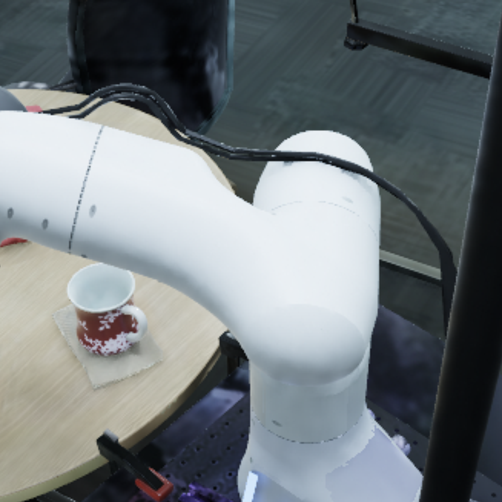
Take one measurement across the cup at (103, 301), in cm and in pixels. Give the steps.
Actual size: about 12.8 cm
Edge pixels: (92, 264), (119, 353)
Apparent size = sqrt((119 - 92)^2 + (353 - 264)^2) = 93 px
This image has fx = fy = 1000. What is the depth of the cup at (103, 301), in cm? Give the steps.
Depth = focal length * actual size / apparent size = 1000 * 12.8 / 93 = 137.6 cm
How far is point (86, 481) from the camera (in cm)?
211.9
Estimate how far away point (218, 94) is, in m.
2.20
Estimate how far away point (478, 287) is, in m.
0.37
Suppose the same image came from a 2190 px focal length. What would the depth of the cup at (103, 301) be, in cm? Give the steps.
Depth = focal length * actual size / apparent size = 2190 * 12.8 / 93 = 301.4 cm
